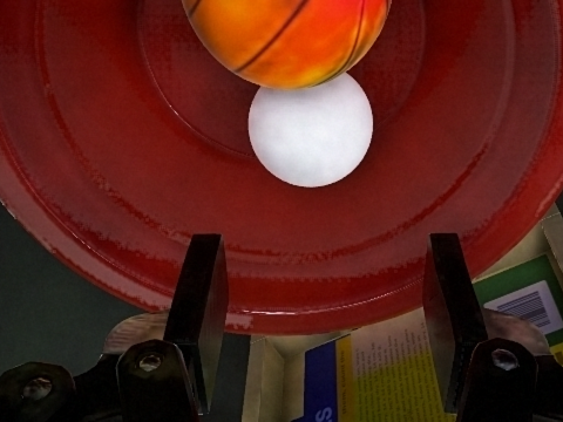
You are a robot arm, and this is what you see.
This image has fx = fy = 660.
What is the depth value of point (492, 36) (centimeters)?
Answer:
Somewhere near 18.7 cm.
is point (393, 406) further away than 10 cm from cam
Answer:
yes
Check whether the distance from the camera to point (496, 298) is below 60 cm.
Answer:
yes
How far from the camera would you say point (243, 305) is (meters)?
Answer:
Roughly 0.220 m from the viewpoint.
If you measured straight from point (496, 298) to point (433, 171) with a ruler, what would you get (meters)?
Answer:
Estimated: 0.067 m.
